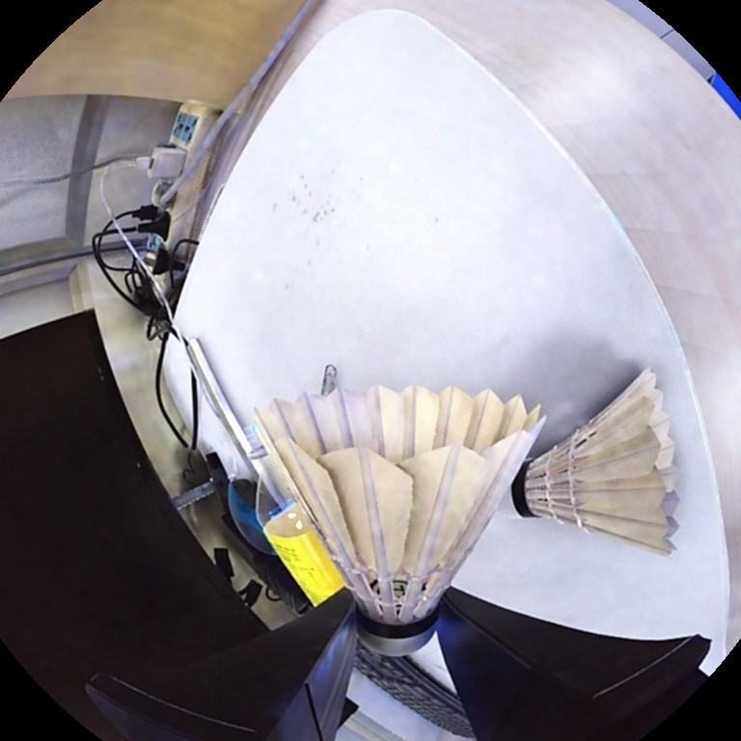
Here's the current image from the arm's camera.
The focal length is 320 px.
depth from camera for the white charger at (161, 165)
=> The white charger at (161, 165) has a depth from the camera of 24.0 centimetres.
How much should the claw move across and up or down to aim at the white charger at (161, 165)?
=> Centering the claw on the white charger at (161, 165) means moving it 23.7 centimetres to the left and 30.0 centimetres up.
